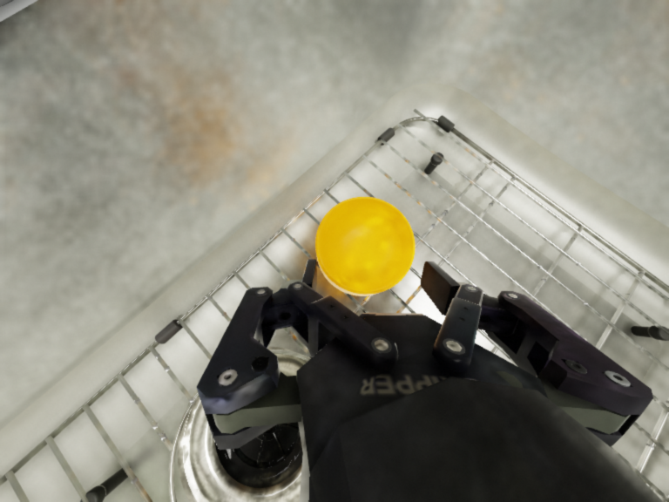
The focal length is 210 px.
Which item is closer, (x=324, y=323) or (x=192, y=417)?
(x=324, y=323)

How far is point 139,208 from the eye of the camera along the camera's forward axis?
103mm

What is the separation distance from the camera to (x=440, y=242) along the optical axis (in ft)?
0.704

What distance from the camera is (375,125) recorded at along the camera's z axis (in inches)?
8.54

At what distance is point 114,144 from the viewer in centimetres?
8.0

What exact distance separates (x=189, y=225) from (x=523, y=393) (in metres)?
0.164

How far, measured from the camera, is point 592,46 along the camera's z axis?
0.473 feet

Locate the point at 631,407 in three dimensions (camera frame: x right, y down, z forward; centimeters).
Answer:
(9.1, 4.8, 6.5)

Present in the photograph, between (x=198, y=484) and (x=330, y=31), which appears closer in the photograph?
(x=330, y=31)

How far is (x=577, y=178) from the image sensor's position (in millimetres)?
198

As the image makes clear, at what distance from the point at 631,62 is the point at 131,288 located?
1.167 ft

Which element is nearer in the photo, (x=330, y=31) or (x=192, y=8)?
(x=192, y=8)

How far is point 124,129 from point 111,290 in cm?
9.7

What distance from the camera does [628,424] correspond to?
2.71 inches

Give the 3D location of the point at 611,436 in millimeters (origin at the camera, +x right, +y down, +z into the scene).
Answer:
(92, 62, 70)

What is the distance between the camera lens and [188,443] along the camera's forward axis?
6.74 inches

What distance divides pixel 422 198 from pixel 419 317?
16.3 cm
